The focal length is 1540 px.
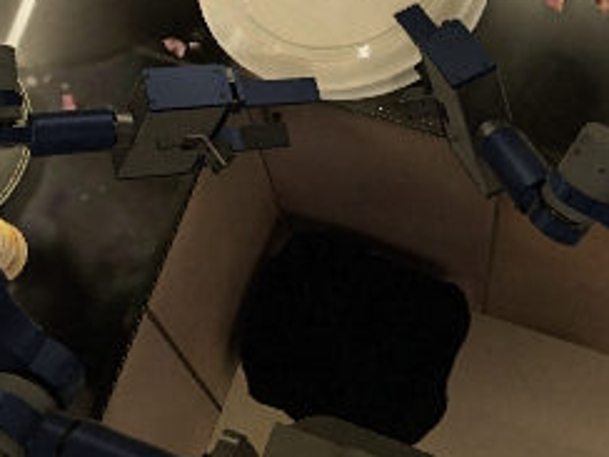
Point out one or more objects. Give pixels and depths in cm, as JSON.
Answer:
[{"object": "black blob", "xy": [355, 345], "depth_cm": 242.0}]

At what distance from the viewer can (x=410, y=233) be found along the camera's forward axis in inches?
84.32

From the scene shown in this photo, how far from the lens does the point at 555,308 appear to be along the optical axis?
224.7 cm

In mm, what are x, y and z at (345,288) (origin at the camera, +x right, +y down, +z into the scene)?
(61, 92, 2399)

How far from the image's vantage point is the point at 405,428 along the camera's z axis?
7.268 ft

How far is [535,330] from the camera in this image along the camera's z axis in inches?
94.98

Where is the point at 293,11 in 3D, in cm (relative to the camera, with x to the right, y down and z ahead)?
(-1.3, -22.8, 164.1)

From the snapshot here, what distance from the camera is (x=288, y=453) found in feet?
3.91

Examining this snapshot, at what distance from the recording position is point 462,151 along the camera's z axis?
1.53 metres

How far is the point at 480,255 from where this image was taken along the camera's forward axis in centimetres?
212.6

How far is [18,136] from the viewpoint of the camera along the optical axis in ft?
4.76
